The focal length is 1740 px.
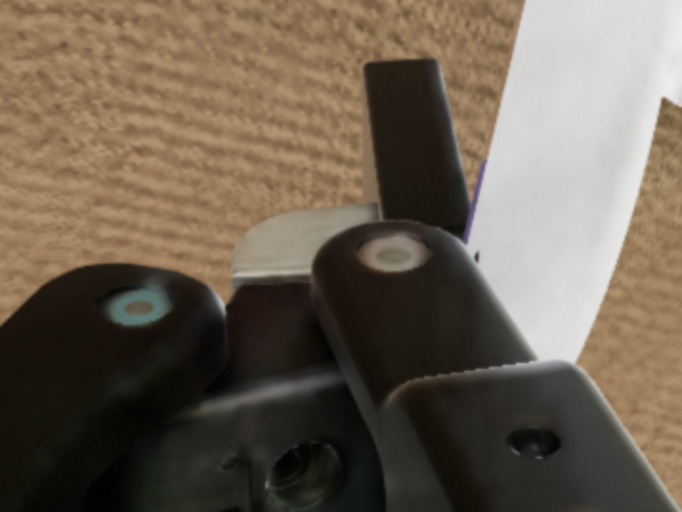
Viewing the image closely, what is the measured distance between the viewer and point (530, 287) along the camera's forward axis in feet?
0.507

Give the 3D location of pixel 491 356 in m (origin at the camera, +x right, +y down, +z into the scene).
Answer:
(0.010, 0.007, 0.114)

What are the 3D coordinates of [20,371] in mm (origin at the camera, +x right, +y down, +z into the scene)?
(-21, 8, 113)

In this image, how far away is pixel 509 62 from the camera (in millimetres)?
124

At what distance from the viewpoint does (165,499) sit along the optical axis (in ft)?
0.401

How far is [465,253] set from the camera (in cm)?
12.6

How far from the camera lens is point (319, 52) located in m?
0.290

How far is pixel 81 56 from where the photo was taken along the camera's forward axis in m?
0.278

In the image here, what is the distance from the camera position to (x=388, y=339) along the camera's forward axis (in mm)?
116

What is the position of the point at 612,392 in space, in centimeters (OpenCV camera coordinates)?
(5.4, 2.7, 34.9)

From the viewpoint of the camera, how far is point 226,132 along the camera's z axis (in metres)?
0.292

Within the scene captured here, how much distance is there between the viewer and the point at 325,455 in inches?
5.07
